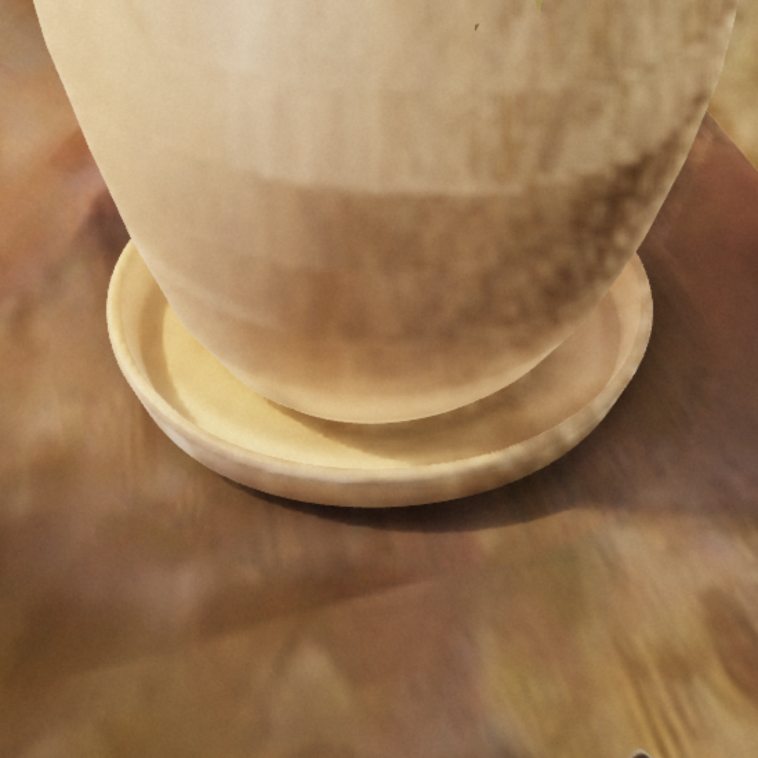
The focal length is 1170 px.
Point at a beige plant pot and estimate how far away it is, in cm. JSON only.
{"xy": [192, 62], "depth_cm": 22.3}
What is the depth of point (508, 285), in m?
0.26
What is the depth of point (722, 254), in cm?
40.6
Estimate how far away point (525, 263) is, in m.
0.26
